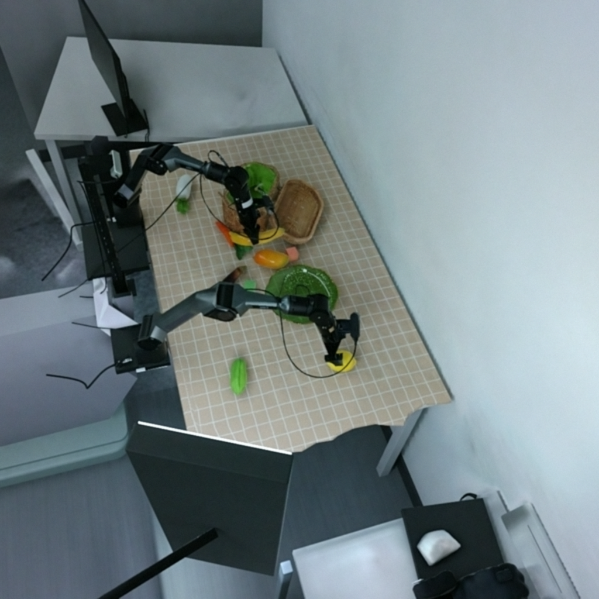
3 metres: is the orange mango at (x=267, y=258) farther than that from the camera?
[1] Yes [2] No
2
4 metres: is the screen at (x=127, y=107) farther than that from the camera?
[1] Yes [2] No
2
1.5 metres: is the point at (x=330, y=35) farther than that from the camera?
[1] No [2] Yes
2
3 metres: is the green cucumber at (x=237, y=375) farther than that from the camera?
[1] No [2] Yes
1
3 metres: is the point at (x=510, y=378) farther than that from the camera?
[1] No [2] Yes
1
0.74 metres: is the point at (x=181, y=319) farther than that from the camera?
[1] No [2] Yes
2
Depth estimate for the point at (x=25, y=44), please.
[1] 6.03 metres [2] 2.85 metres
2
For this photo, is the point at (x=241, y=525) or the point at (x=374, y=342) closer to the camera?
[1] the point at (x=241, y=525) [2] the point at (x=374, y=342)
1
